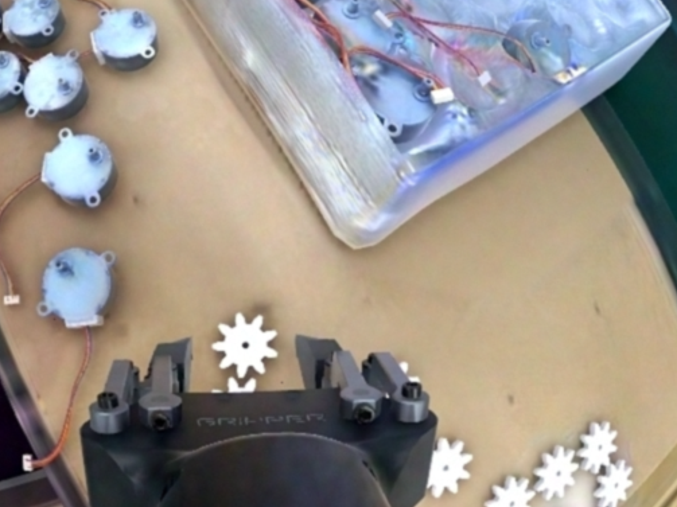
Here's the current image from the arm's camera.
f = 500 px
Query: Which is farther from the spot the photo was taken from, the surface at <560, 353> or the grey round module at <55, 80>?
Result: surface at <560, 353>
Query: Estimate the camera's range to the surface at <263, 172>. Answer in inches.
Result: 10.5
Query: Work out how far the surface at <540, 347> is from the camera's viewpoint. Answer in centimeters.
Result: 28.6
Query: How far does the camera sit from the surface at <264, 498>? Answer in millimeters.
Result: 70
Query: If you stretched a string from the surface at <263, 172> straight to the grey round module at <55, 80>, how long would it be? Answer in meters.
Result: 0.131
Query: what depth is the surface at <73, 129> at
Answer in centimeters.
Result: 24.8
